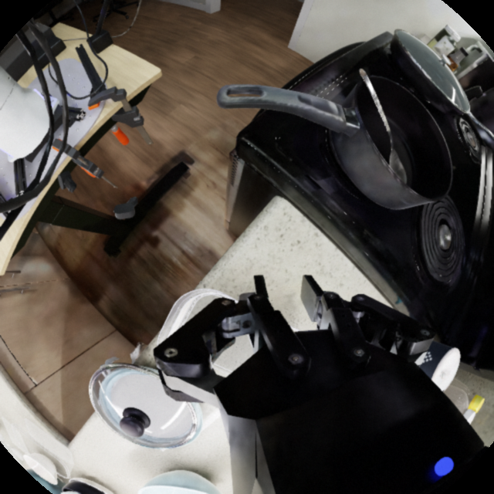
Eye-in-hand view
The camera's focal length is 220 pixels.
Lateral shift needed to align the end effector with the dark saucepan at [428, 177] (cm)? It's 27.0 centimeters right.
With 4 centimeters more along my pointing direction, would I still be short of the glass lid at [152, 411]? No
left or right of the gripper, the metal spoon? Should be right.
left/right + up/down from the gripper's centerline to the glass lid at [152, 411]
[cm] Move the gripper 17.4 centimeters left and 23.4 centimeters down.
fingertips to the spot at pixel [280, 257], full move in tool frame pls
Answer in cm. Measured from the fingertips in gripper coordinates, the spot at pixel [280, 257] lies 2.4 centimeters right, 2.0 centimeters down and 14.3 centimeters forward.
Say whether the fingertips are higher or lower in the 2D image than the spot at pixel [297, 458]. In the 2D image, the fingertips appear higher than the spot at pixel [297, 458].
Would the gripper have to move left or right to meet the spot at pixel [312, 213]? Confirmed: right.
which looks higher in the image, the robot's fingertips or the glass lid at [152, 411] In the image, the robot's fingertips appear higher than the glass lid at [152, 411].
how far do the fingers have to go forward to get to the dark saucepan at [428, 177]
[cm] Roughly 11.3 centimeters ahead of the tips.
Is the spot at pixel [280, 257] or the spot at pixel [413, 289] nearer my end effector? The spot at pixel [280, 257], it's closer.
